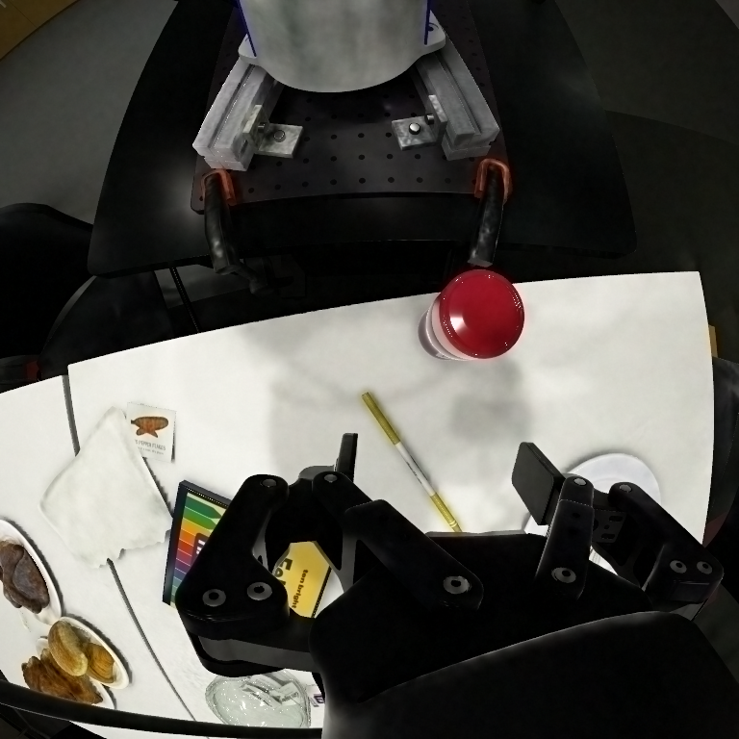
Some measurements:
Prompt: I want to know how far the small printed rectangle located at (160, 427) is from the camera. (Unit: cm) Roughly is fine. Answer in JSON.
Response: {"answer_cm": 32}

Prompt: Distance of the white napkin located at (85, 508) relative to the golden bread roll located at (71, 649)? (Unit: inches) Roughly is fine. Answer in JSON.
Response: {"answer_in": 10}

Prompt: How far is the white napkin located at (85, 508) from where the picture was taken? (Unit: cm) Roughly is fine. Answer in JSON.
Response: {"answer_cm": 32}

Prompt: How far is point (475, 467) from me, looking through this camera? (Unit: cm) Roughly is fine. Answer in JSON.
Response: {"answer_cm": 31}

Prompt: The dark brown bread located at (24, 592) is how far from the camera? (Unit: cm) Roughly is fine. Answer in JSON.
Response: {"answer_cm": 30}

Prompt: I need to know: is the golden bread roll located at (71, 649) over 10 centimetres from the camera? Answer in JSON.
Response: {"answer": true}

